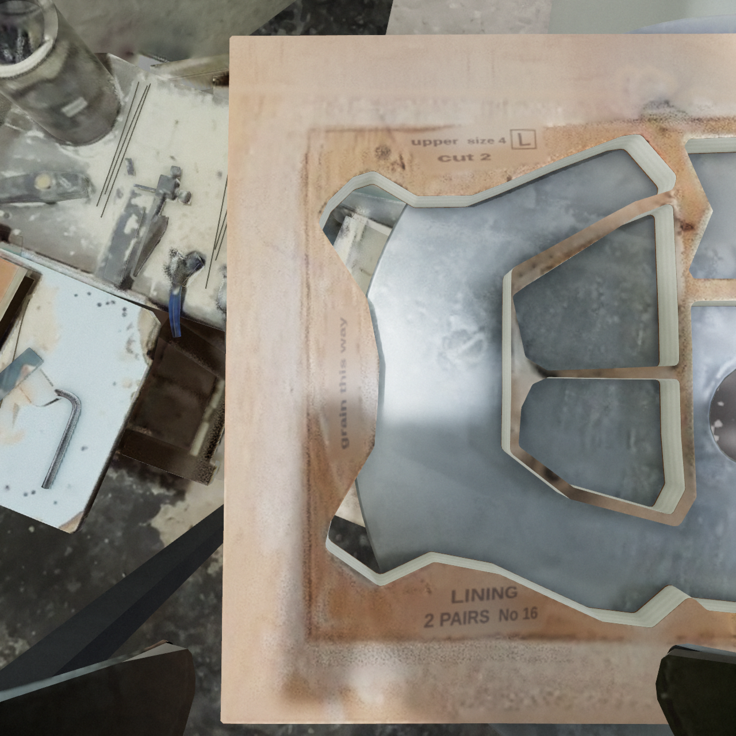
(1) Distance and direction, both horizontal and vertical, from the gripper's aim to point 318,196? (Unit: m) Answer in JSON. Use signs: + is right and down.
Solution: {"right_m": -0.029, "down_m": -0.073}
(2) whats the distance to point 265,717 from the gripper fingers
(Unit: m) Answer in JSON.
Solution: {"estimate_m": 0.129}
(3) How far is the wooden frame panel @ 324,616 displaced sideways from the gripper fingers? (Unit: m) Answer in JSON. Count right as positive.
Solution: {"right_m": -0.026}
(4) In which direction and by how much should the end effector translate sideways to align with point 294,418? (Unit: m) Answer in JSON. Use signs: + is right.
Solution: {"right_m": -0.037}
(5) How much approach distance remains between the fingertips and the wooden frame panel @ 324,616? (Unit: m) Answer in JSON.
Solution: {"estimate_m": 0.074}
